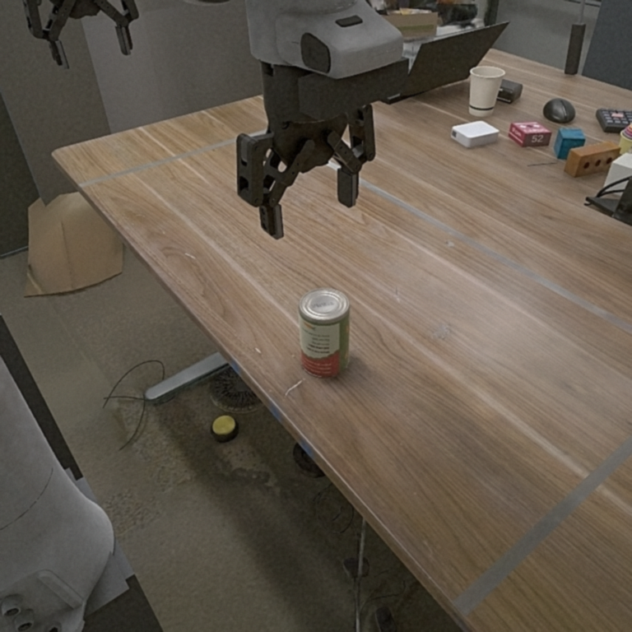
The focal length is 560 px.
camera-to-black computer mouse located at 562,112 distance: 1.45 meters
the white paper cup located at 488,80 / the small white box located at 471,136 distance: 0.21 meters
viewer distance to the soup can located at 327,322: 0.68 meters
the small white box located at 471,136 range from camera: 1.35 meters
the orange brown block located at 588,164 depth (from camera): 1.22 meters
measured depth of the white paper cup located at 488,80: 1.44 meters
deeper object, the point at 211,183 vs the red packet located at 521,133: The red packet located at 521,133
